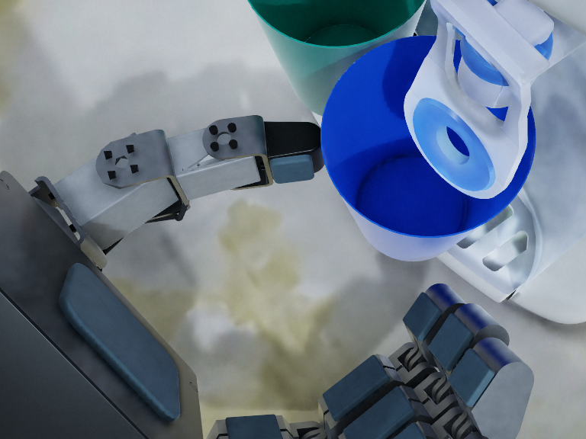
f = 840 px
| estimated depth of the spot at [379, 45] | 0.330 m. |
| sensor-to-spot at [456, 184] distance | 0.302 m. |
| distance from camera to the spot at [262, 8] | 0.379 m. |
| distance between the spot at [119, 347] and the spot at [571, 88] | 0.202 m. |
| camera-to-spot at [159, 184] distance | 0.366 m. |
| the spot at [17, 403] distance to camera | 0.257 m. |
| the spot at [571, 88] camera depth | 0.333 m. |
